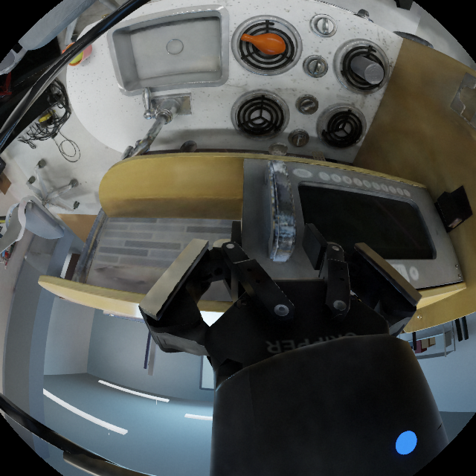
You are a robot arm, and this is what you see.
Would the gripper still be short of pixel <165, 244> after advancing 6 inches in the direction it points? Return a boolean.
false

How much space is there between your fingertips and the grey cylinder at <375, 71> (inches)? Reply in plain English.
Distance is 14.0 inches.

Determine the lateral and vertical displacement of the end effector required to align it with the orange toy at <271, 47> in the gripper's own frame. Give it in inches. Reply in plain English.
The offset is 1.0 inches to the right and 9.5 inches up.

How should I move — left/right, up/down — so the gripper aims at the tap lever at <147, 101> (inches)? Reply in plain English.
Roughly 8.7 inches to the left and 6.3 inches up.

Pixel <329, 170>: left or right of the hand? Reply in plain English.
Easy: right.

